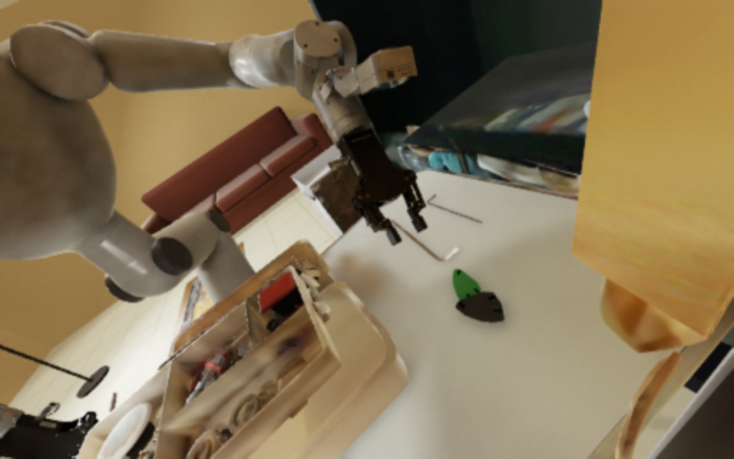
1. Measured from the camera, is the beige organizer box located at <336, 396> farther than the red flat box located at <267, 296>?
Yep
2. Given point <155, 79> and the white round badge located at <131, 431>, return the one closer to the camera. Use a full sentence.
When point <155, 79> and the white round badge located at <131, 431> are compared by distance to the camera, the closer is the white round badge located at <131, 431>.
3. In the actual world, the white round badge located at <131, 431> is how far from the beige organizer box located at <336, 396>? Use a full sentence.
From the white round badge located at <131, 431> to the beige organizer box located at <336, 396> it is 0.234 m.
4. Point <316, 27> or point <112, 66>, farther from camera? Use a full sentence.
When point <316, 27> and point <112, 66> are compared by camera distance, the farther is point <112, 66>.
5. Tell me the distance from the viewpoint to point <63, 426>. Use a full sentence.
Point <63, 426> lies at roughly 0.423 m from the camera.
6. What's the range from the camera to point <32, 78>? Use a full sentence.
The estimated depth of point <32, 78> from the camera is 0.416 m.
